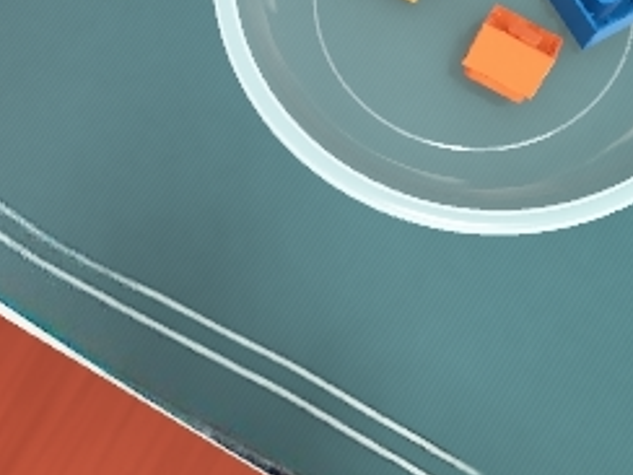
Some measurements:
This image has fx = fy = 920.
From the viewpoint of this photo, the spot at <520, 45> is 377 mm away.
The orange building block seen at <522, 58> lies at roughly 379 mm from the camera.
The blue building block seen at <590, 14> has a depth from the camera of 394 mm.
